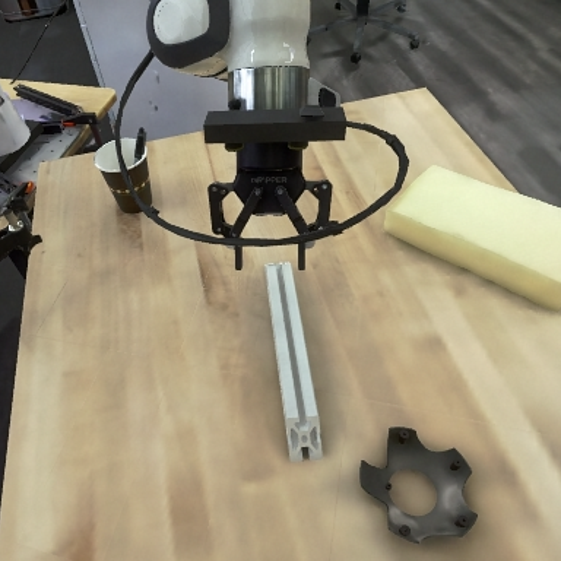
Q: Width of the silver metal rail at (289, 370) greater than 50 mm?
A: no
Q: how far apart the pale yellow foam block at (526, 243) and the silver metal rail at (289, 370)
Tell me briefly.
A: It comes to 373 mm.
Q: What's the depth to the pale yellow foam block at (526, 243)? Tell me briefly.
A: Roughly 655 mm from the viewpoint.
